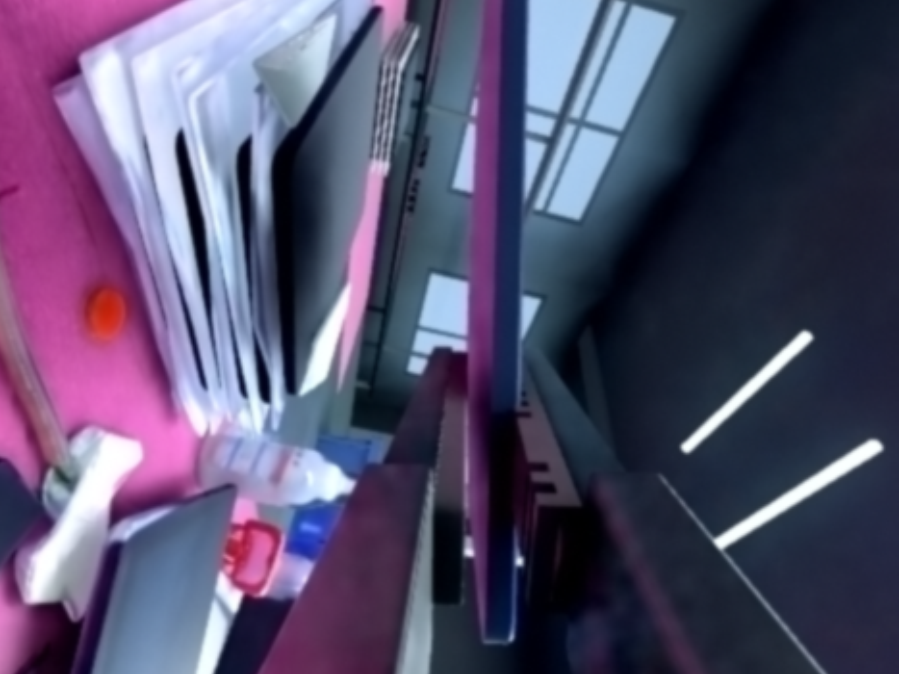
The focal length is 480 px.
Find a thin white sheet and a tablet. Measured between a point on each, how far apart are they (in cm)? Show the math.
Thin white sheet: pixel (226, 91), depth ≈ 18.0 cm
Tablet: pixel (310, 262), depth ≈ 28.5 cm
Difference in the image plane ≈ 3.4 cm
Depth difference = 28.5 - 18.0 = 10.5 cm
Straight-line distance = sqrt(difference in the image plane^2 + depth difference^2) = sqrt(3.4^2 + 10.5^2) = 11.0 cm
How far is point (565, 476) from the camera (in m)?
0.047
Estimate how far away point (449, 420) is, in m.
0.060
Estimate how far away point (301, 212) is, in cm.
23.9
